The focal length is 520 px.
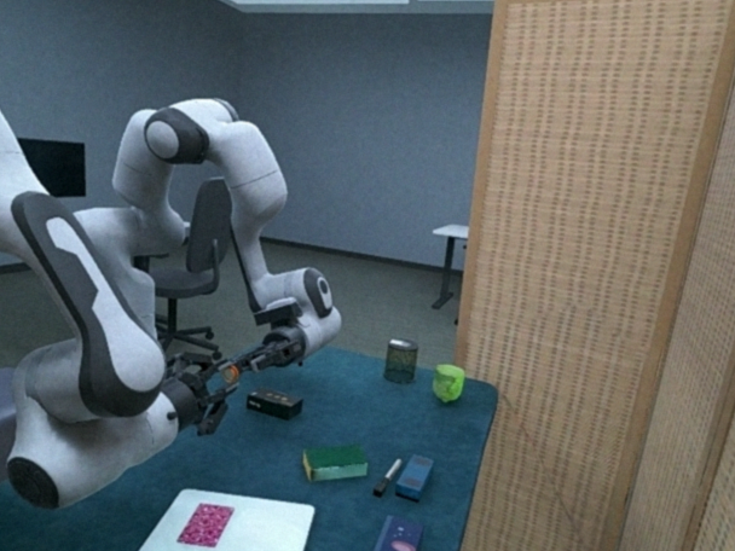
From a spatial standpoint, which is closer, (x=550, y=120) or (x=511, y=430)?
(x=550, y=120)

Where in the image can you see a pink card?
(216,520)

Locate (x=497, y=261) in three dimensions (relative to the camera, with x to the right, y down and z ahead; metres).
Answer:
(0.346, -0.037, 1.379)

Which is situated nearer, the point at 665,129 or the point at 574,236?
the point at 665,129

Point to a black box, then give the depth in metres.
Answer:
(293,404), 1.119 metres

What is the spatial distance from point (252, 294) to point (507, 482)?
89.8cm

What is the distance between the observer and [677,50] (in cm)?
111.3

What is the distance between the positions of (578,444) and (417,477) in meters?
0.62

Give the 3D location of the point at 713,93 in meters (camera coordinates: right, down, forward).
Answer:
(0.729, -0.382, 1.088)

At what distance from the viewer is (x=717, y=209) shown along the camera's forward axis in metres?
0.99

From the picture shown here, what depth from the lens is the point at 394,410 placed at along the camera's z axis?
1212mm

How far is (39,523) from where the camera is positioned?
2.488ft

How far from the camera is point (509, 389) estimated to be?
1.41 metres

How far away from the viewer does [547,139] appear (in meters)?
1.27

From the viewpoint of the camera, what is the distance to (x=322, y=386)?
4.270 ft

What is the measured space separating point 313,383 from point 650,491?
78.4cm

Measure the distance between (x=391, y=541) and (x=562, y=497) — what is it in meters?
0.83

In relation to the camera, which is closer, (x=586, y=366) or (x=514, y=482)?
(x=586, y=366)

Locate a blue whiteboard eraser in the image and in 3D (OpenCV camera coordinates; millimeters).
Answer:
(409, 488), at (72, 366, 887)

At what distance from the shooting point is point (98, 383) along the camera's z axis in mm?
532
